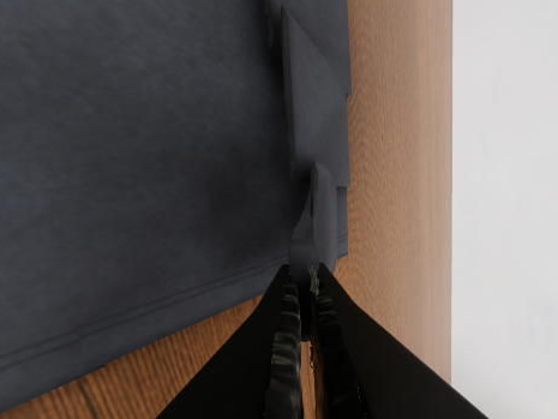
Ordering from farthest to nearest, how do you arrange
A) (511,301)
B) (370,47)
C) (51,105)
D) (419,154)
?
1. (511,301)
2. (419,154)
3. (370,47)
4. (51,105)

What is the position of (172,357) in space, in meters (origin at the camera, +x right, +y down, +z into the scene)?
(-0.048, 0.070, 0.119)

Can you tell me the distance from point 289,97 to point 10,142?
0.094 m

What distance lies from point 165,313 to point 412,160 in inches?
11.50

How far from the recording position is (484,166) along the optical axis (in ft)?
1.125

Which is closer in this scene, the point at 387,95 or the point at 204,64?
the point at 204,64

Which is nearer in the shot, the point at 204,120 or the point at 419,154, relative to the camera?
the point at 204,120

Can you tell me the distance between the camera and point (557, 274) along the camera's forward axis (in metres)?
0.300

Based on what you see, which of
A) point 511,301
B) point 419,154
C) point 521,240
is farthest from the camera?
point 511,301

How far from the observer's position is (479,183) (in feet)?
1.159

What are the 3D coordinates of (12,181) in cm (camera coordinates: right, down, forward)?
(-7.8, -0.8, 8.3)

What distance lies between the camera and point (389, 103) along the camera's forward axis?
0.228 metres

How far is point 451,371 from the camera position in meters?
0.472

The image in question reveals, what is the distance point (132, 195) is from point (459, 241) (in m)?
0.508

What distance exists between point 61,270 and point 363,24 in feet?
0.830

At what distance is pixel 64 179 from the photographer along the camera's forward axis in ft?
0.294

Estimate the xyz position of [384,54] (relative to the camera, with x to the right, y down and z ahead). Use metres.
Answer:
(0.107, -0.152, 0.216)

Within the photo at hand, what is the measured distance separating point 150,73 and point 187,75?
1.5 cm

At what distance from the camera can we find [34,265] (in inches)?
3.42

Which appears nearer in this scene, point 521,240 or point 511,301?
point 521,240

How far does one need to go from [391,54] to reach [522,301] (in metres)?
0.455

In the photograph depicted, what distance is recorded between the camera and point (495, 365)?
39.9cm

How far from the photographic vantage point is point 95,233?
0.312ft
